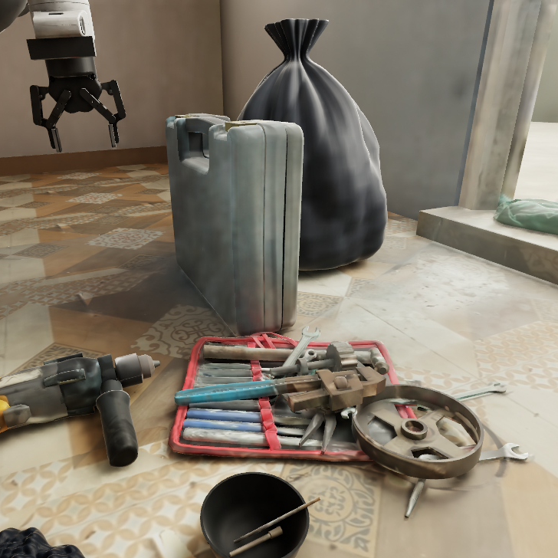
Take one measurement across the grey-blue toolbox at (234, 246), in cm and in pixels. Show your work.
Actual size: about 35.0 cm
Endpoints: (234, 121), (234, 333)
Size in pixels = 333 - 121 = 212 px
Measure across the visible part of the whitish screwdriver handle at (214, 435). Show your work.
Actual size: about 10.3 cm
Endpoints: (183, 433), (265, 439)
Size in pixels = sqrt((265 - 183)^2 + (439 - 433)^2) = 82 px
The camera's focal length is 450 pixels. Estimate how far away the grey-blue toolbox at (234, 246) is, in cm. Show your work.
Distance = focal length * actual size / size in pixels = 450 * 35.0 / 212 = 74.3 cm
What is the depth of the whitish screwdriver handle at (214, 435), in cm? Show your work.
Distance = focal length * actual size / size in pixels = 450 * 10.3 / 82 = 56.5 cm
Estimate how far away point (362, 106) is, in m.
1.63
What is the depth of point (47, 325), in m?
0.87
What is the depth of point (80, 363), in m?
0.62
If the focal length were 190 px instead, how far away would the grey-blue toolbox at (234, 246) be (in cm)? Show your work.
Distance = focal length * actual size / size in pixels = 190 * 35.0 / 212 = 31.4 cm
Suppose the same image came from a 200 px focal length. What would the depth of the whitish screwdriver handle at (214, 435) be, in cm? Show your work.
Distance = focal length * actual size / size in pixels = 200 * 10.3 / 82 = 25.1 cm
